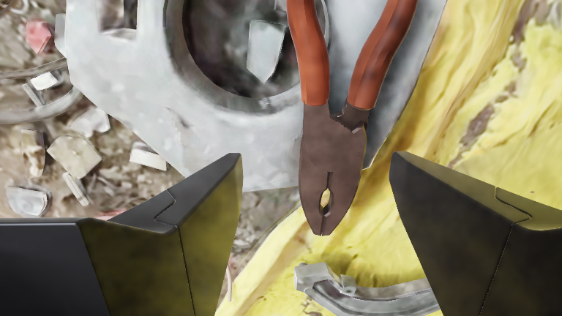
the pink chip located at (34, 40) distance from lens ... 19.5 cm
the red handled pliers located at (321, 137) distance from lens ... 15.3 cm
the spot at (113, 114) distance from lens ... 16.9 cm
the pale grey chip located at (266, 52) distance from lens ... 18.3 cm
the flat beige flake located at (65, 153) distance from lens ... 23.0 cm
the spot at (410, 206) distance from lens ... 9.3 cm
